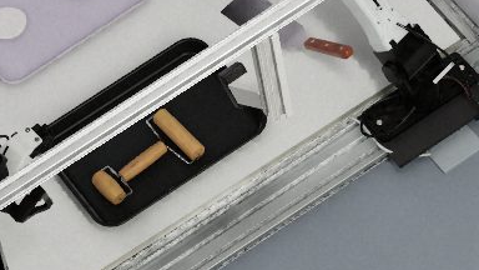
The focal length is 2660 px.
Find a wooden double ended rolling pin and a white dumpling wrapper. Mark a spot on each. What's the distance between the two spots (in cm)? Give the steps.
Wooden double ended rolling pin: pixel (166, 125), depth ~ 446.1 cm
White dumpling wrapper: pixel (10, 18), depth ~ 464.9 cm
Gap across the image ~ 33.3 cm
Depth gap = 464.9 - 446.1 = 18.8 cm
Straight-line distance = sqrt(gap across the image**2 + depth gap**2) = sqrt(33.3**2 + 18.8**2) = 38.2 cm
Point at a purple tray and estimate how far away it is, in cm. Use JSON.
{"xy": [46, 24], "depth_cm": 463.4}
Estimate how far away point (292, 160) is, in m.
4.42
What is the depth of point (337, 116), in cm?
444.7
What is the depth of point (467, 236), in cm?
431.9
